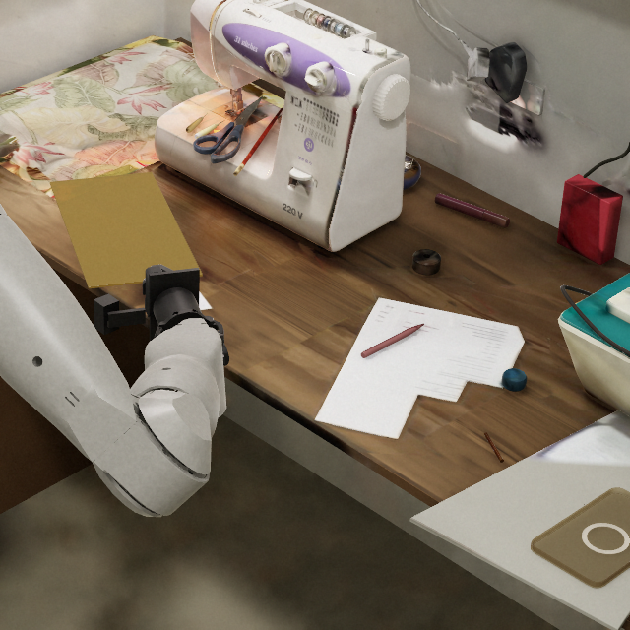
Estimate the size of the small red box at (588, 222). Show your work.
Physical span ≈ 10.9 cm
Endpoints: (583, 256), (595, 182)
Span in pixels = √((595 − 583)² + (256 − 182)²) = 75 px
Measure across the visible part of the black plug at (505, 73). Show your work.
Physical span ≈ 8.3 cm
Endpoints: (501, 98), (511, 42)
Span in pixels = √((511 − 501)² + (98 − 42)²) = 57 px
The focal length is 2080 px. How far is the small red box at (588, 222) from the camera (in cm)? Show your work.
Depth = focal length × physical span ÷ span in pixels = 2080 × 10.9 ÷ 75 = 302.3 cm
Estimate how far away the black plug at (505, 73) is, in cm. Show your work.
Depth = focal length × physical span ÷ span in pixels = 2080 × 8.3 ÷ 57 = 302.9 cm
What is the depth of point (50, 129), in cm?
318.9
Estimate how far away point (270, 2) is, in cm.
295.7
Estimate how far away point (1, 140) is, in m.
3.152
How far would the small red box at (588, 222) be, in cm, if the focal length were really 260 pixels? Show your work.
Depth = focal length × physical span ÷ span in pixels = 260 × 10.9 ÷ 75 = 37.8 cm
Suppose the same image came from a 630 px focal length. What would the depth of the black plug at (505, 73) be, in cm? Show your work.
Depth = focal length × physical span ÷ span in pixels = 630 × 8.3 ÷ 57 = 91.7 cm
